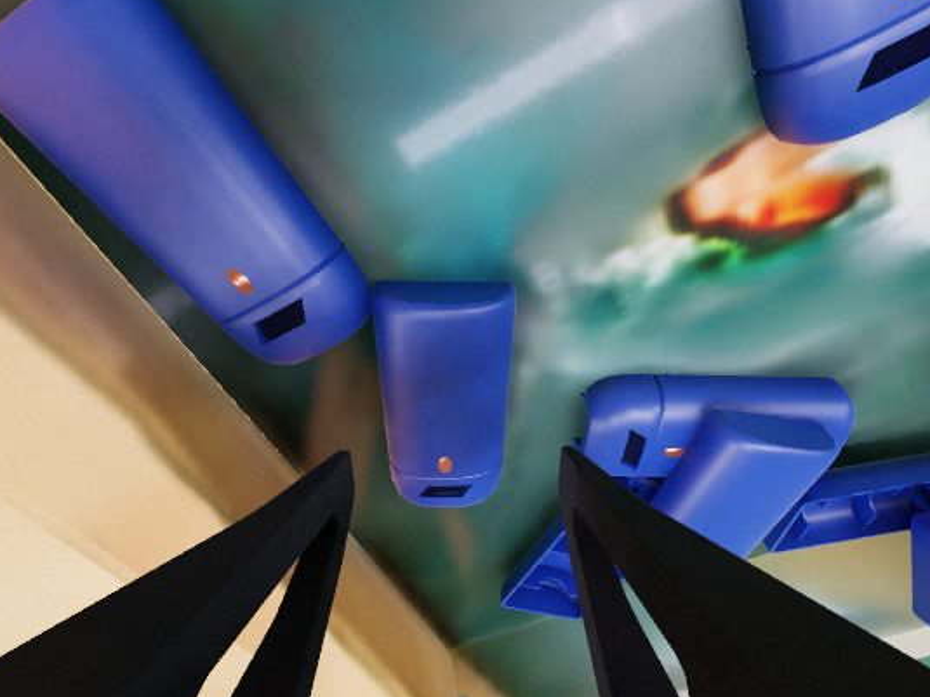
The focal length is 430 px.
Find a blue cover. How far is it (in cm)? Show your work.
Location: (454, 378)
Opposite edges: (382, 393), (509, 393)
Size in pixels = 509 - 382 = 127 px
True size: about 4.0 cm
Depth = focal length * true size / size in pixels = 430 * 4.0 / 127 = 13.5 cm
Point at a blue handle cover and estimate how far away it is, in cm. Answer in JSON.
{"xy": [652, 407], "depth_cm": 14.0}
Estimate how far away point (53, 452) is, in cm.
8.0
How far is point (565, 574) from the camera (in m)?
0.203
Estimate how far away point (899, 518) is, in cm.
18.0
